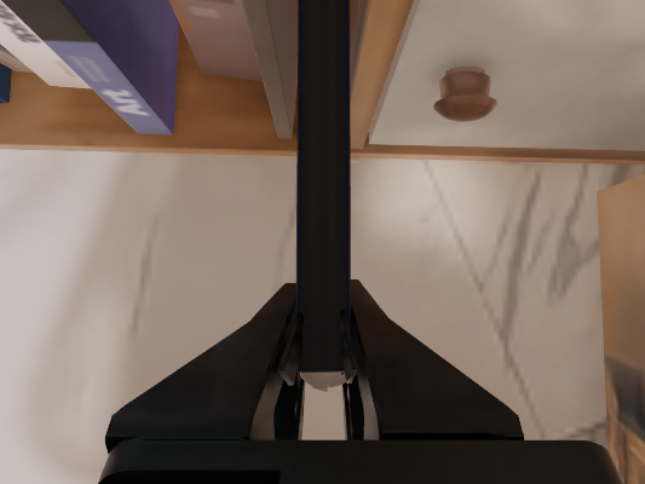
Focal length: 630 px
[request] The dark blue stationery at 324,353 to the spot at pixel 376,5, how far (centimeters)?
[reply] approx 12.3 centimeters
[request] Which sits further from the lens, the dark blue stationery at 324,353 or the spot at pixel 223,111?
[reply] The spot at pixel 223,111 is more distant.
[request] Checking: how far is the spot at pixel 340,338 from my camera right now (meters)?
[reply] About 0.136 meters from the camera.
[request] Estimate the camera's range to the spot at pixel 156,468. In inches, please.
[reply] That's 3.3 inches.
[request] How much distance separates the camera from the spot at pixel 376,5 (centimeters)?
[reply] About 20.5 centimeters.
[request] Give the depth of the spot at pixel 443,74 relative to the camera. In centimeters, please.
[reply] Looks like 26.8 centimeters.
